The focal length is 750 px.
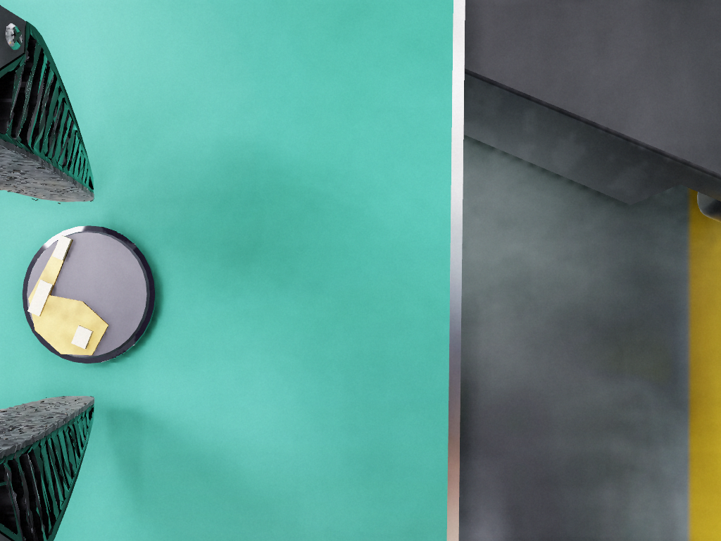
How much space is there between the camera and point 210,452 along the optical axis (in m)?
0.198

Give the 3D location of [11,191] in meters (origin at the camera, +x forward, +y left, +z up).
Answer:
(0.176, 0.082, 0.019)

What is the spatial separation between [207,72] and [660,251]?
824mm

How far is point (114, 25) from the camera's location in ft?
0.670

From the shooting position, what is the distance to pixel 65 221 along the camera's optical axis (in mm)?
204

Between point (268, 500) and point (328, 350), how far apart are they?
0.042 m

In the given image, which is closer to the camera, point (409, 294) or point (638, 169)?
point (409, 294)

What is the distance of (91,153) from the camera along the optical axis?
20.4 cm

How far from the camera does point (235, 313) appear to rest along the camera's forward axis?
0.199m

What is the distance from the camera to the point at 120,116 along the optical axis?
0.667 ft

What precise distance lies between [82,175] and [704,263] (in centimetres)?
87.9

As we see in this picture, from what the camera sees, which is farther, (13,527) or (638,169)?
(638,169)

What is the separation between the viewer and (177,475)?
19.9cm

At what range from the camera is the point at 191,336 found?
200mm

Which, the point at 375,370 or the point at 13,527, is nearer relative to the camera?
the point at 13,527

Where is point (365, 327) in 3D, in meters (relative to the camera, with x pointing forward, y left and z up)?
(0.196, -0.001, -0.015)

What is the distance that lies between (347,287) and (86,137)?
0.082 m
